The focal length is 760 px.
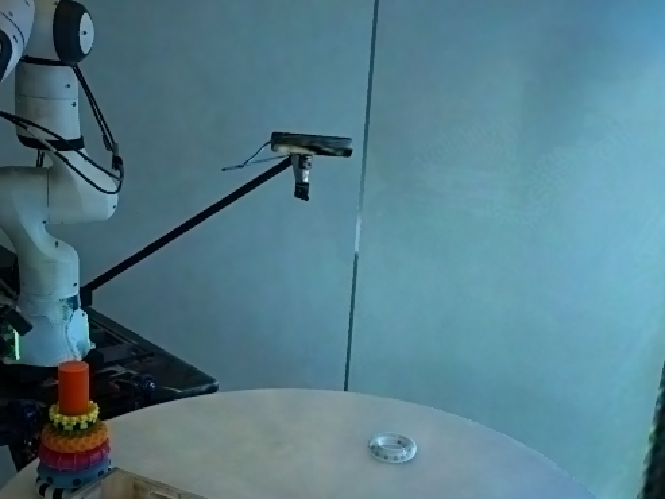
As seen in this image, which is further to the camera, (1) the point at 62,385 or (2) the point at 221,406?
(2) the point at 221,406

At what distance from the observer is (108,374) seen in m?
1.630

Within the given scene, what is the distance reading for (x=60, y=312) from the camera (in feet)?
5.036

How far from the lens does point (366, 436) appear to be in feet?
4.390

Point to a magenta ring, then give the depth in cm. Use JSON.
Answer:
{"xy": [95, 459], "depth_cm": 107.4}

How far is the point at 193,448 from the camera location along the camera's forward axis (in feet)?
4.118

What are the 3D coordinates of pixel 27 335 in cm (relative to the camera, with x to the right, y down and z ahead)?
(-60.1, 17.1, 153.1)

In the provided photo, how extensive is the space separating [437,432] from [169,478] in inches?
19.33

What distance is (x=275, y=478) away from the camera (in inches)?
46.41

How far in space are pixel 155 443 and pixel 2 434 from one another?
0.304 m

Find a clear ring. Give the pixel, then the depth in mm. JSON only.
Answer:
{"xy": [408, 452], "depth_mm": 1251}

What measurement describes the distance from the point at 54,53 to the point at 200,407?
2.191 ft

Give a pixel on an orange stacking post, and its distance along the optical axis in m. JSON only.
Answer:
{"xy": [69, 372], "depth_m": 1.055}

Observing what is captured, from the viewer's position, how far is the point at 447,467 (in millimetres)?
1246

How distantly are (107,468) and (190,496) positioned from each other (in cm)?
16.1

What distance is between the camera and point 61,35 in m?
1.313

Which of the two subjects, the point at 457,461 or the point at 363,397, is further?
the point at 363,397

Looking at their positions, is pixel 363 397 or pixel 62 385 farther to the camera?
pixel 363 397

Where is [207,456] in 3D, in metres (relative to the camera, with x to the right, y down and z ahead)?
(-0.204, 0.337, 1.232)

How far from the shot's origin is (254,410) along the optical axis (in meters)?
1.410
